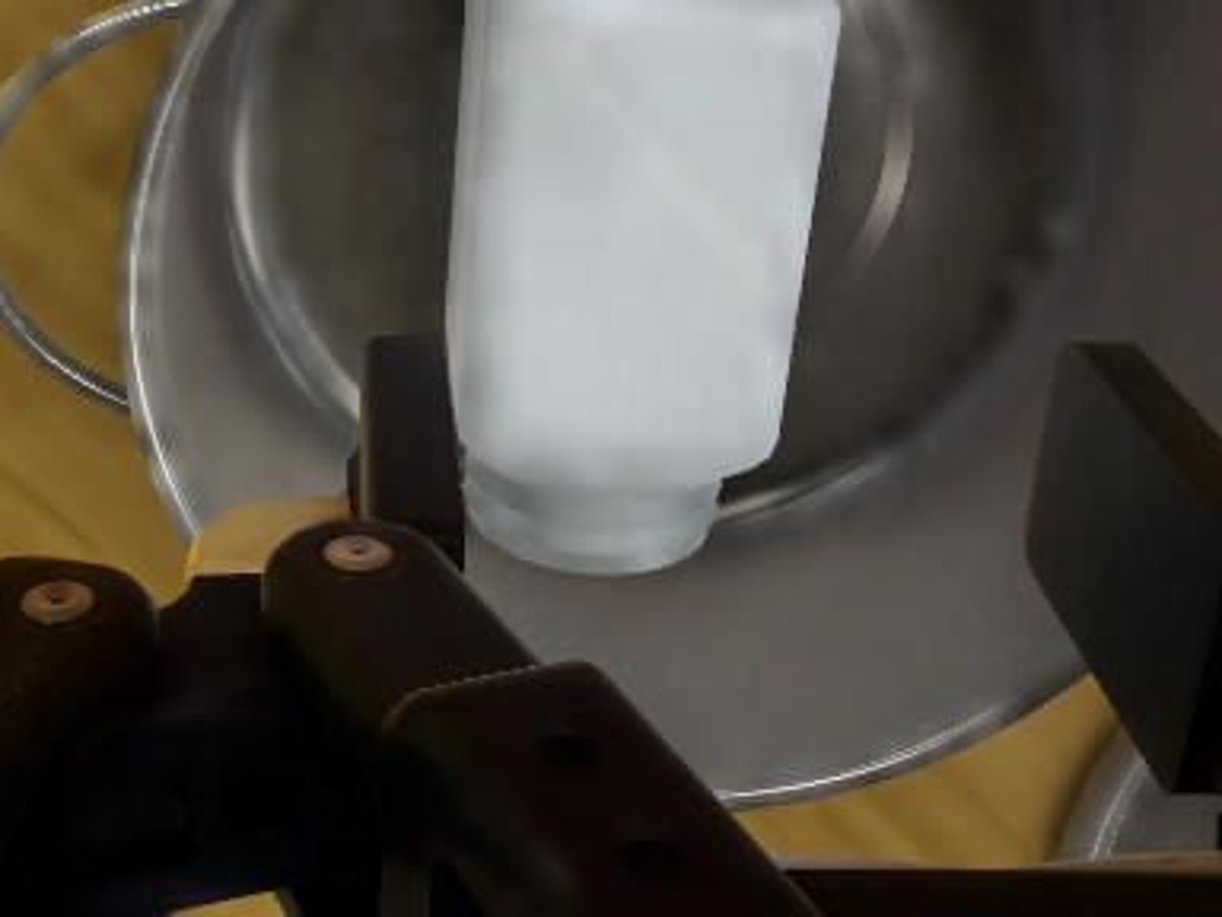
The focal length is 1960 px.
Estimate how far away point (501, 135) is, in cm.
20.2
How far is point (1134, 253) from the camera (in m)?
0.235
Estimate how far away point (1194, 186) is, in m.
0.219
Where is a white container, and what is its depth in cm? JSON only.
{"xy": [650, 288], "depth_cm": 21.0}
